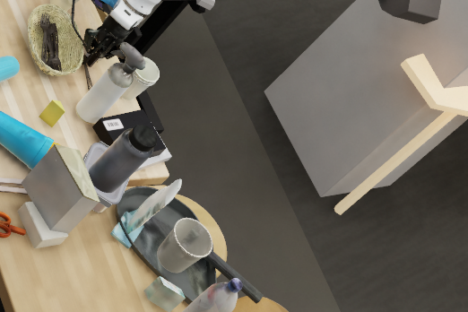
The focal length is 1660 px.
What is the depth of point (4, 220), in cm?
397.0
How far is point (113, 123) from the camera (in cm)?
427.7
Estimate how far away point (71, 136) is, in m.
4.251
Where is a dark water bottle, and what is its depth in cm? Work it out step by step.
Pixel: (122, 151)
Edges: (105, 150), (131, 174)
Span in pixels = √((131 − 105)² + (174 − 150)²) = 35 px
Real span ≈ 8.7 cm
Distance from the camera = focal length × real span / span in pixels = 1660 × 8.7 / 35 = 412.6 cm
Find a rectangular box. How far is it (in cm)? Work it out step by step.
Pixel: (56, 183)
Edges: (44, 156), (82, 218)
Span in pixels = √((82 − 44)² + (218 − 156)²) = 73 px
Real span ≈ 17.4 cm
Distance from the camera = focal length × real span / span in pixels = 1660 × 17.4 / 73 = 395.7 cm
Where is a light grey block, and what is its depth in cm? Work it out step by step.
Pixel: (28, 210)
Edges: (17, 210), (55, 244)
Span in pixels = √((55 − 17)² + (244 − 210)²) = 51 px
Real span ≈ 12.2 cm
Distance from the camera = focal length × real span / span in pixels = 1660 × 12.2 / 51 = 397.1 cm
